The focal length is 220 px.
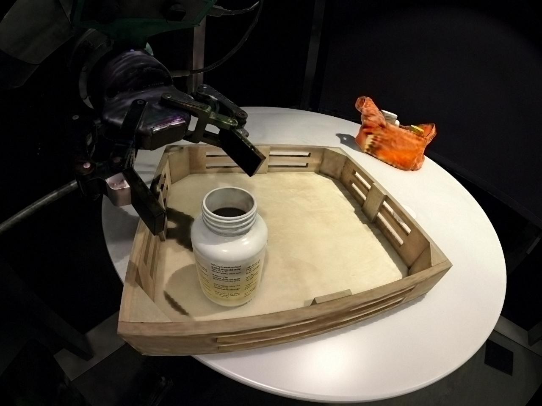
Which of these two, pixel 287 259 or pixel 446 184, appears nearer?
pixel 287 259

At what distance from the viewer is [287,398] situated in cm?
82.4

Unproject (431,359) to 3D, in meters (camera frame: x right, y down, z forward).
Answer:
(0.156, 0.153, 0.141)

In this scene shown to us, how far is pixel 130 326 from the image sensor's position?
0.105 meters

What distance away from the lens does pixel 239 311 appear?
17.7 cm

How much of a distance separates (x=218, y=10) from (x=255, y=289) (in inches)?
10.89

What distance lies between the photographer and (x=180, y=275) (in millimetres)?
197

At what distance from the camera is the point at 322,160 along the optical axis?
0.388 m

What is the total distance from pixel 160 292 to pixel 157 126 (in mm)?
143

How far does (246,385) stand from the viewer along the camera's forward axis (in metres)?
0.864

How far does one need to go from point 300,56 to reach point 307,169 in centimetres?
134.6

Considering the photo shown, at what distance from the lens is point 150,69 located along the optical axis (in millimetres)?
139

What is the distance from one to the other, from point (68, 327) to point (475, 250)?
1.627 metres

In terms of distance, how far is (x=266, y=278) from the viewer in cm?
20.9

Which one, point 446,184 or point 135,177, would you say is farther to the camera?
point 446,184

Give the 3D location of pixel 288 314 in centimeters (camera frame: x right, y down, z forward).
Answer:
(1.1, 7.1, 13.2)

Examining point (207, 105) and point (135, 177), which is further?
point (207, 105)

